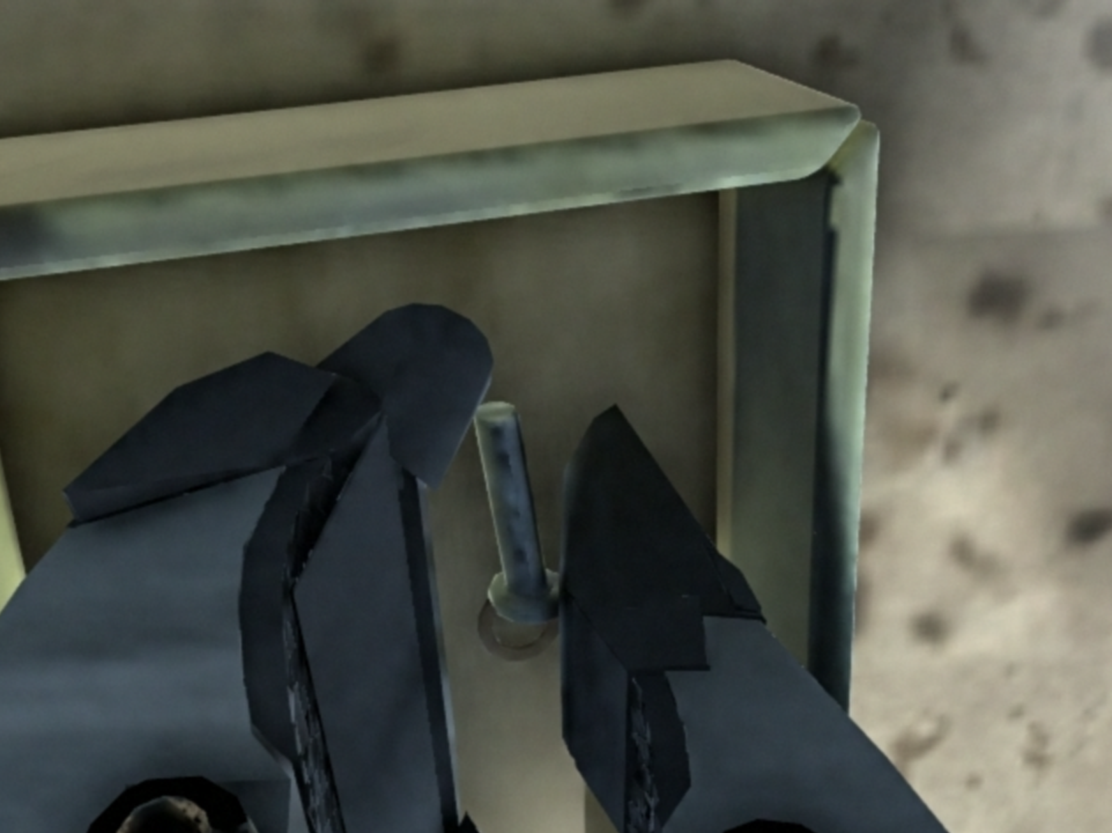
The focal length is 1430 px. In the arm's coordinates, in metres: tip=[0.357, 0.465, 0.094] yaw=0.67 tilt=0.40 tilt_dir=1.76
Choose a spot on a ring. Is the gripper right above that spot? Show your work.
Ring: at (508, 656)
Spot straight below the gripper: (484, 418)
Gap right in the picture ≈ 0.000 m
Gap up in the picture ≈ -0.028 m
Picture right, in the arm's axes = (cos(yaw), sin(yaw)) = (cos(0.67), sin(0.67)) = (0.784, 0.621)
Picture up, in the arm's axes = (-sin(yaw), cos(yaw)) = (-0.621, 0.784)
Move = gap right · picture right + gap up · picture up = 0.000 · (0.784, 0.621) + (-0.028) · (-0.621, 0.784) = (0.017, -0.022) m
Target = tip + move = (0.357, 0.465) + (0.017, -0.022) = (0.374, 0.443) m
Length of the move = √(0.017² + (-0.022)²) = 0.028 m
Lined up (within 0.02 m)? 0.028 ≥ 0.02, so no
